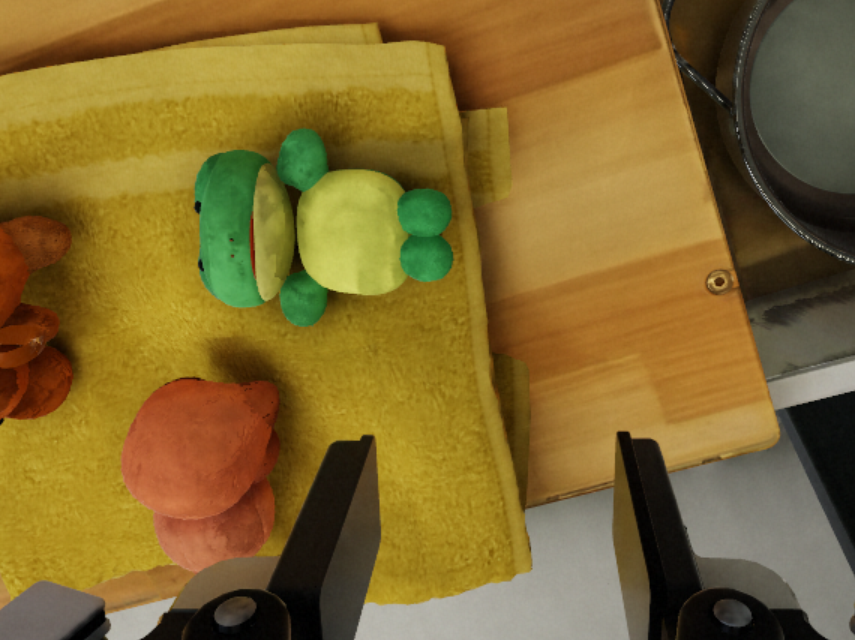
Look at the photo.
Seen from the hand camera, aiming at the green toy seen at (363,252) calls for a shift up.
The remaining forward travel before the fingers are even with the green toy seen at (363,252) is 3.2 inches.
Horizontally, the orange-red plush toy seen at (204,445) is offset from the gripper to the left.
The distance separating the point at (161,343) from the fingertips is 6.5 inches.
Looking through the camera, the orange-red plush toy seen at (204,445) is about 8.4 inches away.
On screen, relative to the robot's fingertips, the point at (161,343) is higher.
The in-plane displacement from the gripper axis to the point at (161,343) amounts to 4.5 inches left and 1.1 inches down.
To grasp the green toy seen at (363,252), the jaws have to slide left.
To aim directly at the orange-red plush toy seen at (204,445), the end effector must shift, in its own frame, down.
